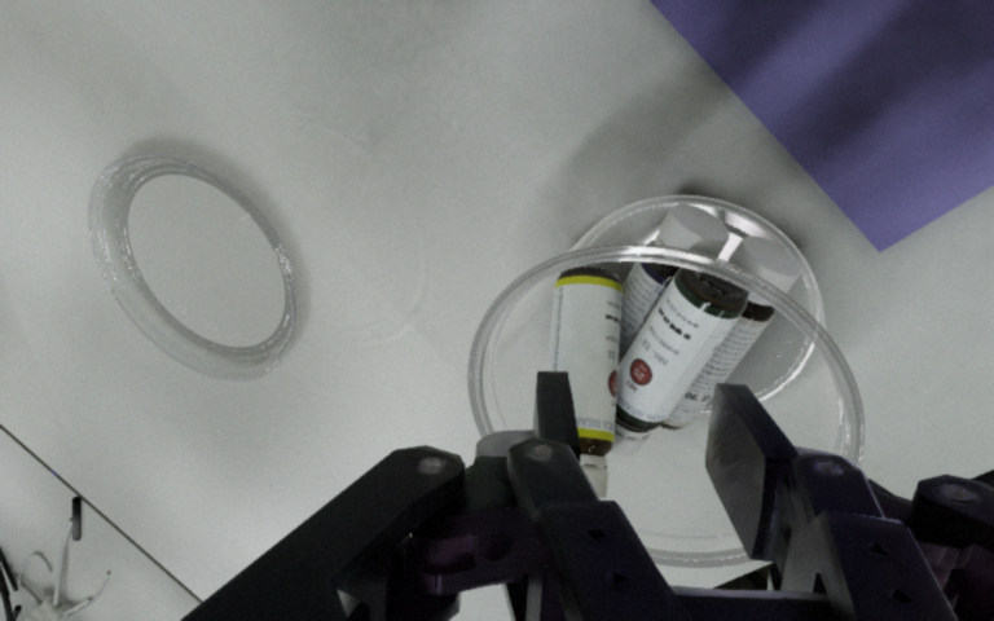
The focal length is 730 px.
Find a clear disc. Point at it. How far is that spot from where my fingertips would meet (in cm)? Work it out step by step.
Where the fingertips would meet: at (633, 415), depth ≈ 17.0 cm
Clear disc: at (221, 304), depth ≈ 37.3 cm
Forward = object depth - fingertip depth = 37.3 - 17.0 = 20.3 cm
Right of the fingertips ≈ -17.1 cm
Down from the fingertips ≈ -2.7 cm
Distance = sqrt(forward^2 + right^2 + down^2) = sqrt(20.3^2 + (-17.1)^2 + (-2.7)^2) = 26.7 cm
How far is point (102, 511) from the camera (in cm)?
53.4
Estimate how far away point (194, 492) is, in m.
0.473
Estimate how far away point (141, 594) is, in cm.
57.6
